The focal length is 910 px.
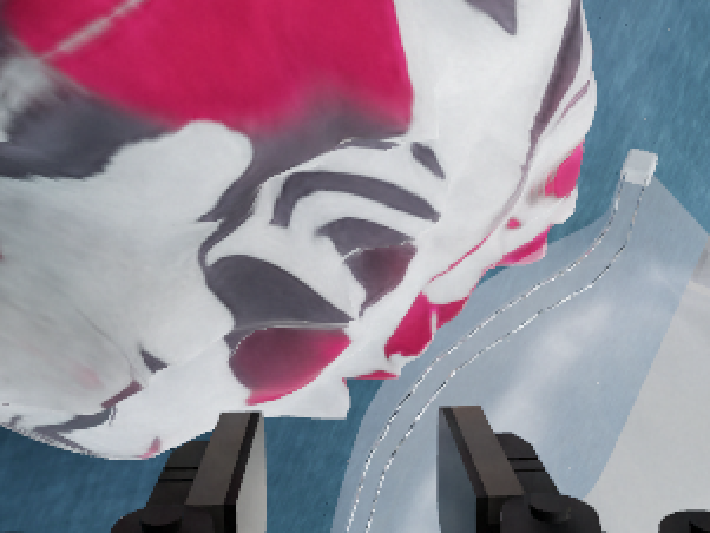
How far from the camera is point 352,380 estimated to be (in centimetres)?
36.9

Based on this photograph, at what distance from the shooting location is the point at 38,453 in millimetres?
238

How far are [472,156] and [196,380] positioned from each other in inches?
3.37

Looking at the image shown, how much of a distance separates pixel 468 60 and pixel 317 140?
47mm

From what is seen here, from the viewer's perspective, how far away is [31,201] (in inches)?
6.32

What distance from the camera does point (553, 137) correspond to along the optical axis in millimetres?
236

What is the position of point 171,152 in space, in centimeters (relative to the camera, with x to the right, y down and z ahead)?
(-3.2, -2.0, 15.8)

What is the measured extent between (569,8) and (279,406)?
0.127 meters

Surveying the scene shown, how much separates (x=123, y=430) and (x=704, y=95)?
56.6cm

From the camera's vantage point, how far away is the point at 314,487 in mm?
379

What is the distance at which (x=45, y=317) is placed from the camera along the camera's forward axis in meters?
0.160

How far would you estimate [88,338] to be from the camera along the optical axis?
0.165m

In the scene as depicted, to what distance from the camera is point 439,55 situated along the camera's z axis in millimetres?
189

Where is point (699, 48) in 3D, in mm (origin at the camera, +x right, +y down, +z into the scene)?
(231, -146, 596)

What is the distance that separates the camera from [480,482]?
12.3 cm

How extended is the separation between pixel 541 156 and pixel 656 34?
316 mm

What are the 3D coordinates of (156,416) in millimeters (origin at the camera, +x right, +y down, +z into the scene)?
(-45, 34, 209)
